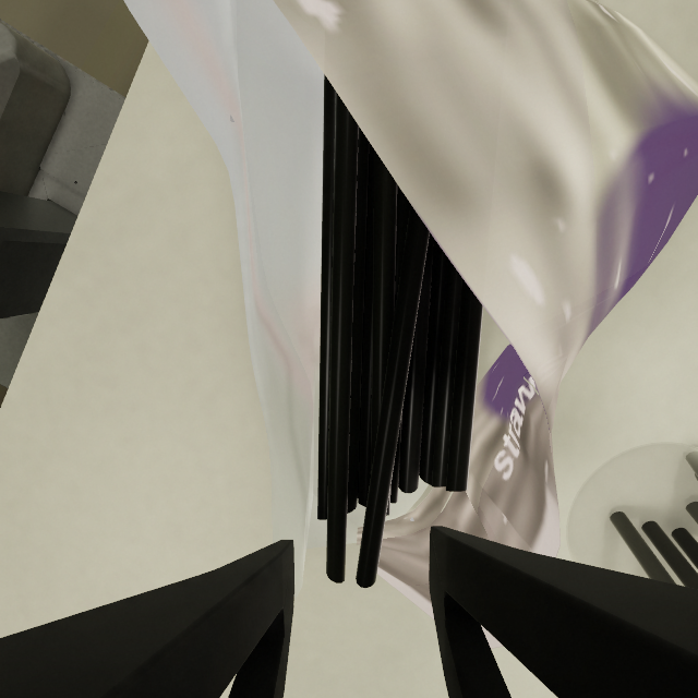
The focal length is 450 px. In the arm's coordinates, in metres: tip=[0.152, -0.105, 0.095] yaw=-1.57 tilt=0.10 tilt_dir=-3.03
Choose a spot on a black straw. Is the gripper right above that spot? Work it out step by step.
Black straw: pixel (370, 526)
Spot straight below the gripper: (352, 413)
Offset right in the picture ≈ 0.007 m
Offset up in the picture ≈ -0.044 m
Picture right, in the arm's axes = (cos(yaw), sin(yaw)) = (cos(-1.57), sin(-1.57)) = (0.001, -1.000)
Picture up, in the arm's axes = (-sin(yaw), cos(yaw)) = (1.000, 0.001)
Move = offset right * picture right + offset up * picture up = 0.007 * (0.001, -1.000) + (-0.044) * (1.000, 0.001) = (-0.044, -0.007) m
Target = tip + move = (0.152, -0.105) + (-0.044, -0.007) = (0.108, -0.112) m
Distance to move = sqrt((-0.044)^2 + (-0.007)^2) = 0.045 m
Lined up (within 0.02 m)? 0.045 >= 0.02, so no
